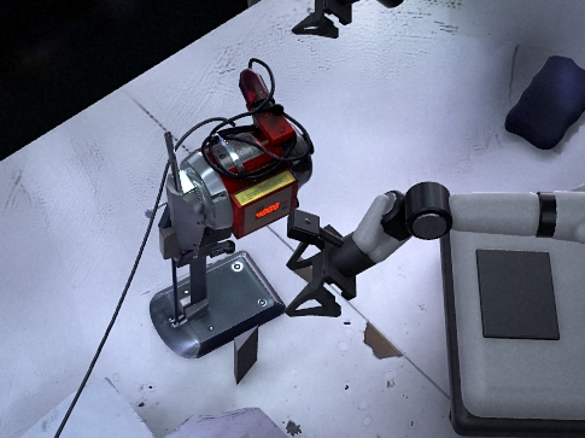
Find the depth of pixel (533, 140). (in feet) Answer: 8.9 feet
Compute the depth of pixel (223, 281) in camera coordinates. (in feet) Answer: 8.1 feet
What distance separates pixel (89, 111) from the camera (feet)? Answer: 8.9 feet
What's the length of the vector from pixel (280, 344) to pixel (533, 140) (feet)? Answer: 2.6 feet
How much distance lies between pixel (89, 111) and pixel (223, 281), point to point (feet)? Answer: 1.8 feet
